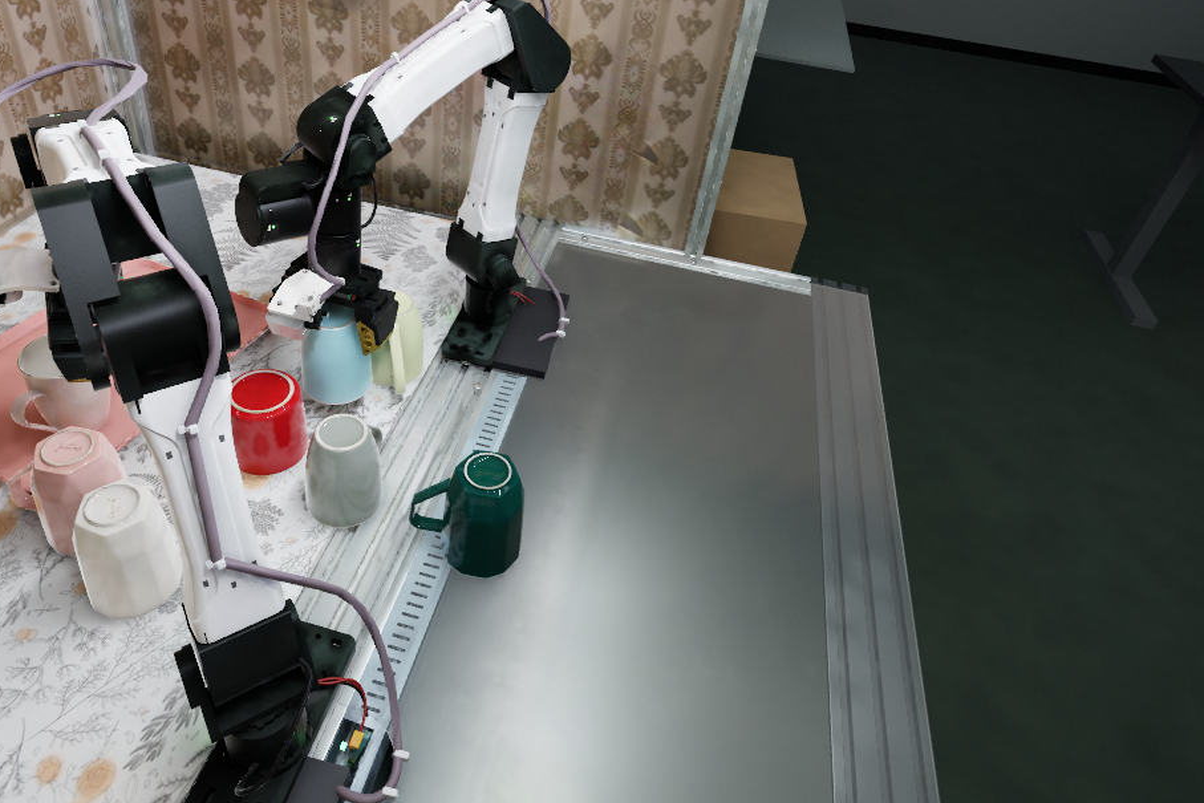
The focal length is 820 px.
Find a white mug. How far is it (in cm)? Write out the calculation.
Position in the image: (122, 520)
Edges: (104, 485), (146, 613)
Size in the image = √((146 − 104)² + (613 − 485)²) = 135 px
Real size ≈ 12.8 cm
Distance from the camera = focal length × real size / size in the image = 820 × 12.8 / 135 = 77.7 cm
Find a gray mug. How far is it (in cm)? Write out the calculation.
Position in the image: (331, 502)
Edges: (343, 414), (343, 527)
Size in the image = 527 − 414 = 113 px
Real size ≈ 12.0 cm
Distance from the camera = focal length × real size / size in the image = 820 × 12.0 / 113 = 87.1 cm
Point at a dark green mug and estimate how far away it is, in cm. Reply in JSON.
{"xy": [482, 528], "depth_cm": 77.8}
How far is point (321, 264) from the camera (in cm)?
87.2
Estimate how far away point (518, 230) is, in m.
1.203
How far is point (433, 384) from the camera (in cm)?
106.2
